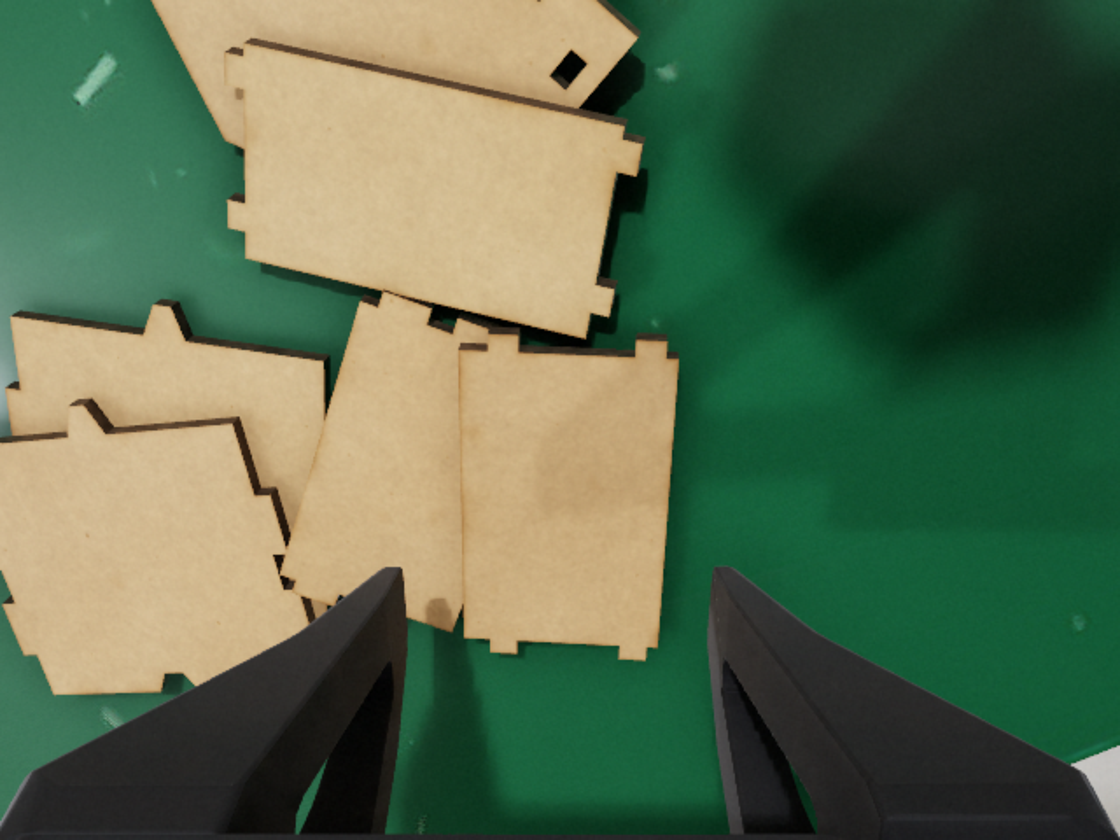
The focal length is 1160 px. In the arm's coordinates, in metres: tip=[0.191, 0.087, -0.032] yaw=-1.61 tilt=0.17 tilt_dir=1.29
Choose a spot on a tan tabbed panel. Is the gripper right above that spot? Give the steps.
Tan tabbed panel: pixel (69, 350)
Spot straight below the gripper: (575, 541)
Error right in the image ≈ -0.085 m
Error up in the image ≈ 0.027 m
Image right, in the arm's axes = (cos(yaw), sin(yaw)) = (cos(-1.61), sin(-1.61)) = (-0.039, -0.999)
Image up, in the arm's axes = (-sin(yaw), cos(yaw)) = (0.999, -0.039)
Move = error right × image right + error up × image up = -0.085 × (-0.039, -0.999) + 0.027 × (0.999, -0.039) = (0.030, 0.084) m
Goal = tip + move = (0.191, 0.087) + (0.030, 0.084) = (0.221, 0.171) m
Length of the move = √(0.030² + 0.084²) = 0.089 m
Lined up (within 0.02 m)? 0.089 ≥ 0.02, so no
